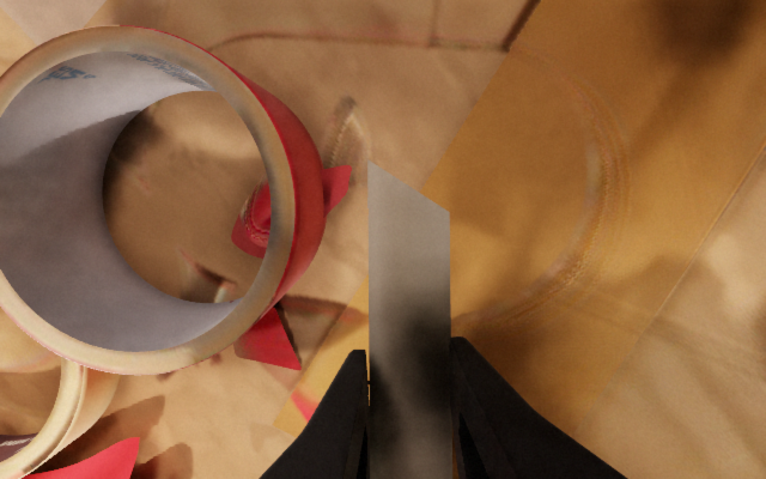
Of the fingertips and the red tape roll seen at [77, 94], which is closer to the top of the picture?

The red tape roll seen at [77, 94] is closer to the top edge than the fingertips.

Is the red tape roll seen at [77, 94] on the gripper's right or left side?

Looks like left.

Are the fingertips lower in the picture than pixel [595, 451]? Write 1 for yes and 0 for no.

0.

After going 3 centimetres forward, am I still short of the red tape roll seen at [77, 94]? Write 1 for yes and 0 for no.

1

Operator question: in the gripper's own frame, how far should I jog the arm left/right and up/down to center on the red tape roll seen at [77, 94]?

Shift 9.0 centimetres to the left and 4.0 centimetres up.

